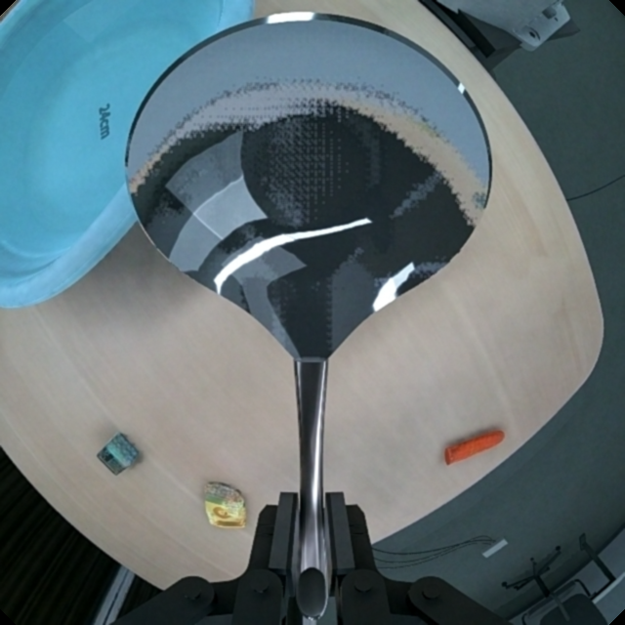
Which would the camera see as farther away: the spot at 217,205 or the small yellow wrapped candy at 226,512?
The small yellow wrapped candy at 226,512.
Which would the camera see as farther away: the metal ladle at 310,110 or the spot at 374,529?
The spot at 374,529.
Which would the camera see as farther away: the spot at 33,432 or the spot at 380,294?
The spot at 33,432.
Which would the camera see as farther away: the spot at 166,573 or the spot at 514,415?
The spot at 166,573.
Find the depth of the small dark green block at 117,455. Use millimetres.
194 millimeters.
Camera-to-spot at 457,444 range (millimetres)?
219 millimeters.
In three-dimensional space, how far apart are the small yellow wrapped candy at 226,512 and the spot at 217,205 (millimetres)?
261 millimeters.
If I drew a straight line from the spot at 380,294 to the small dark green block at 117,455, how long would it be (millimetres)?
251 millimeters.
